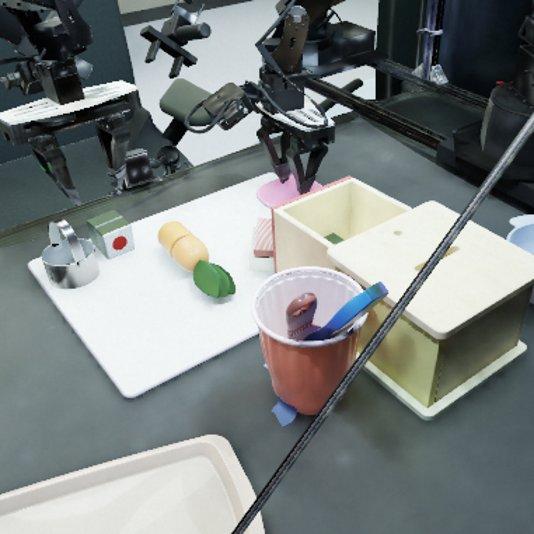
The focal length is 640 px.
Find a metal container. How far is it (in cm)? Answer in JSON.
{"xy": [53, 254], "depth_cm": 75.2}
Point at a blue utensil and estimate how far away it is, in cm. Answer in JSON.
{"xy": [337, 325], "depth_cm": 50.7}
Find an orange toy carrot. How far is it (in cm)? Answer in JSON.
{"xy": [213, 274], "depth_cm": 71.1}
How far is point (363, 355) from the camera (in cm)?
10.1
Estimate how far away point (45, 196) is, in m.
1.228
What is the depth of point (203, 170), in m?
0.967
